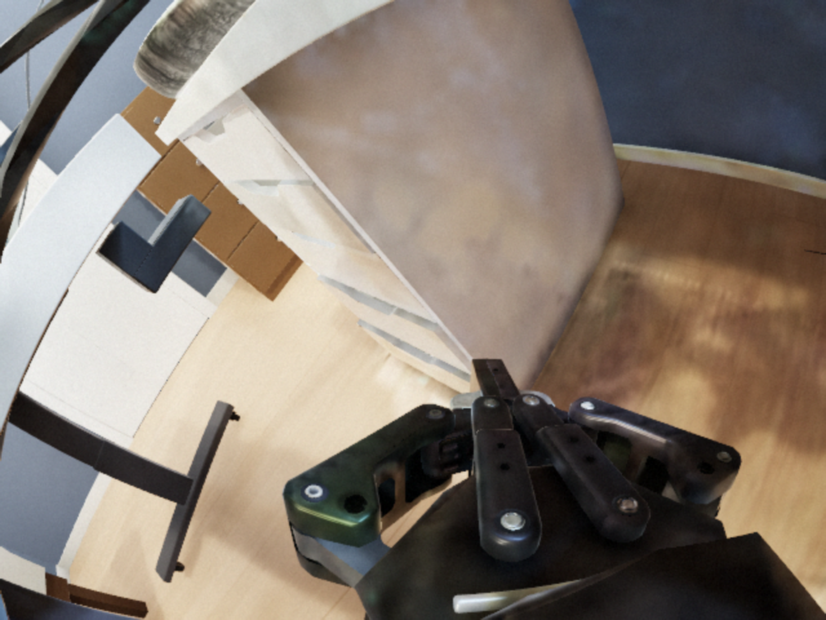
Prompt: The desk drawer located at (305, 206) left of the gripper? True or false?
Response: true

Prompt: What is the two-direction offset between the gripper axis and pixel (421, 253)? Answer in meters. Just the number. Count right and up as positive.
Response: [-0.019, 0.017]

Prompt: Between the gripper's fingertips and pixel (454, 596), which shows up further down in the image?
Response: pixel (454, 596)

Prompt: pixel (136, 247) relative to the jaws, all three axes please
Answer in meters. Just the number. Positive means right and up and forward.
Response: [-0.207, 0.058, 0.058]

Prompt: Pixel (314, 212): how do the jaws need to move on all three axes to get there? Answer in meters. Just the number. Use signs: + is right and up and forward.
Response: [-0.138, 0.067, 0.280]

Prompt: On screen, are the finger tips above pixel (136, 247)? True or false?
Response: false

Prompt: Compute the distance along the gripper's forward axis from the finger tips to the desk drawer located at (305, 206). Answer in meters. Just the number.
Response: 0.282

